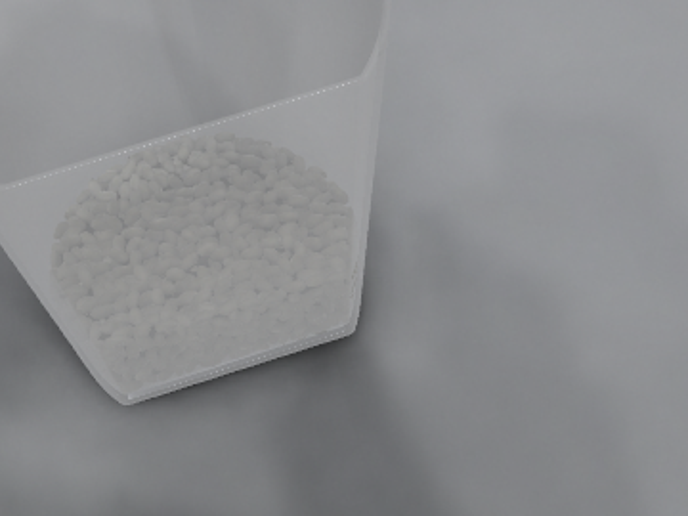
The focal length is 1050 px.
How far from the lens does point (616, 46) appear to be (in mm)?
246

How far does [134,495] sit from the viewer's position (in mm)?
191

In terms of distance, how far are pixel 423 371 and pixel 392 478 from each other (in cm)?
2.2

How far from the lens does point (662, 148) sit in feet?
0.755

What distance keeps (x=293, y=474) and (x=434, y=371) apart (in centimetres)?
3.3

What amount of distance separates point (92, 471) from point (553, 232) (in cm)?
10.3

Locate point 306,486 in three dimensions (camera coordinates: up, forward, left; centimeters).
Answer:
(-4.1, 19.2, 0.7)

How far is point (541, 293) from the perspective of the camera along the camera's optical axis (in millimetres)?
212

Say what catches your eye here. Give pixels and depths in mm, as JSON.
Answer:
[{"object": "translucent plastic measuring cup", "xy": [115, 60], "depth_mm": 194}]

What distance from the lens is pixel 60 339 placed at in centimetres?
20.9

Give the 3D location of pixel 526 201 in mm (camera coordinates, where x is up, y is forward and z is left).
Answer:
(12, 224, -37)

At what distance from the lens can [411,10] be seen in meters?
0.256

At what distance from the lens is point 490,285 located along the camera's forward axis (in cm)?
21.3

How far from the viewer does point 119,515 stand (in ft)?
0.621

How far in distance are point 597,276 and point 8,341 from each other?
11.8 cm
